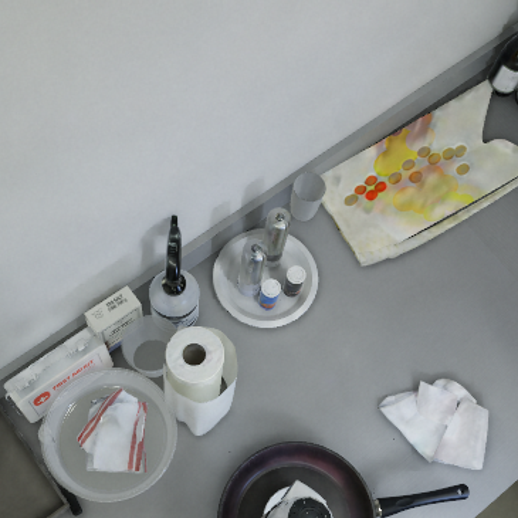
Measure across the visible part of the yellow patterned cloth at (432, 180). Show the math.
True size: about 26.0 cm
Endpoints: (403, 128), (457, 222)
Size in pixels = sqrt((457 - 403)^2 + (222 - 128)^2) = 108 px
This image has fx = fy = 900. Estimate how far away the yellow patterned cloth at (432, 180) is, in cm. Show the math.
Depth = focal length * true size / size in pixels = 900 * 26.0 / 108 = 216.7 cm
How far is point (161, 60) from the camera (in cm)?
120.2
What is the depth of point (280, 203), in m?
2.007
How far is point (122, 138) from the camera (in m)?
1.308
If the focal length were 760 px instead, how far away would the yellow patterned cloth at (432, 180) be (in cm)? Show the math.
Depth = focal length * true size / size in pixels = 760 * 26.0 / 108 = 183.0 cm
